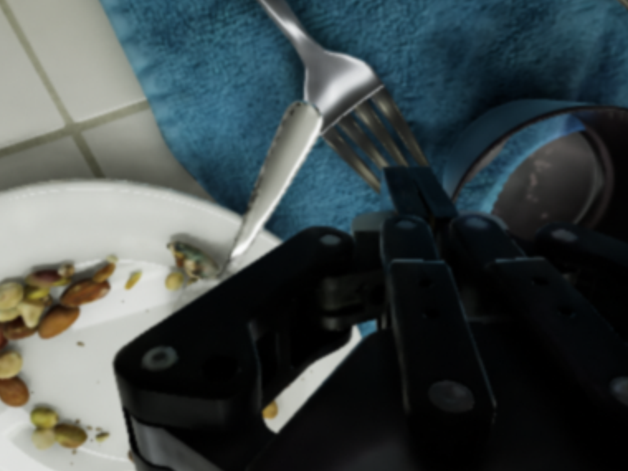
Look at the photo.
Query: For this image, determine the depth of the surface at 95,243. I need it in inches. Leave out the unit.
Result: 8.8
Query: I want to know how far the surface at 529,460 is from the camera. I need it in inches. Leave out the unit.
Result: 2.8
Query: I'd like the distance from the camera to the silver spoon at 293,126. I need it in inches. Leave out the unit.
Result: 7.1
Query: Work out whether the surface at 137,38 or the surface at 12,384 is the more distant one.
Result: surface at 12,384
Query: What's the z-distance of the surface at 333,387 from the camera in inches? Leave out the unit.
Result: 3.3
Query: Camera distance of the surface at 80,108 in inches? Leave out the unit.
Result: 8.1
